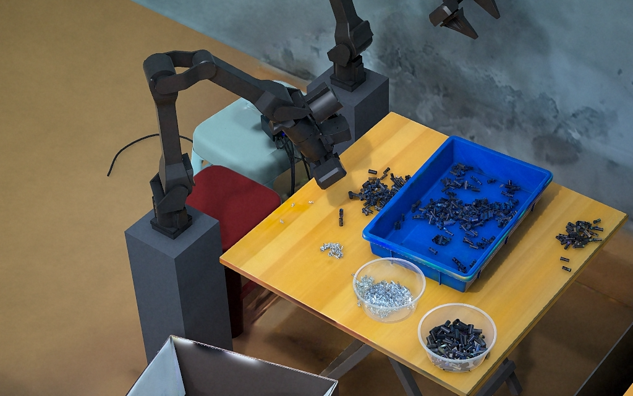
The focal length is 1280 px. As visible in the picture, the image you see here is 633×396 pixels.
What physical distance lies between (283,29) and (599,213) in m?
1.46

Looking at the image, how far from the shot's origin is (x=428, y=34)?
3.44m

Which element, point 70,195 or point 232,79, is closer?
point 232,79

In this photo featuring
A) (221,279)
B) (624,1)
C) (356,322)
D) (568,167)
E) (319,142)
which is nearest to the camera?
(356,322)

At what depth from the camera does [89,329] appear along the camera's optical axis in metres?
3.13

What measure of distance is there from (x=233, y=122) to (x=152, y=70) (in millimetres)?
915

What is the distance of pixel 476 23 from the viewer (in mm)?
3304

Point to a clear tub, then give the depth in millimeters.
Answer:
(383,266), 2487 millimeters

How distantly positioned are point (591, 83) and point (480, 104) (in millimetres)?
374

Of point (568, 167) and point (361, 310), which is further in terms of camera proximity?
point (568, 167)

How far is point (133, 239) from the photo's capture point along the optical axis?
2647 millimetres

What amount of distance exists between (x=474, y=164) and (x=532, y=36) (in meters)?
0.60

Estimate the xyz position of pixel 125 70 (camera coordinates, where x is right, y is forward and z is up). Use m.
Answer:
(-0.587, 3.933, 0.393)

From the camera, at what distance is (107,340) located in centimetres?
309.9

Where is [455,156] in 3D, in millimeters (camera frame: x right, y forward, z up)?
(301, 2771, 89)

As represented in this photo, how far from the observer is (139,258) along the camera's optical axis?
8.789 ft

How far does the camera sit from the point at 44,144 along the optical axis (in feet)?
12.05

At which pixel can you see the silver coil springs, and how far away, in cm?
[381,290], 248.1 cm

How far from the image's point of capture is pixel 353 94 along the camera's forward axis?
117.59 inches
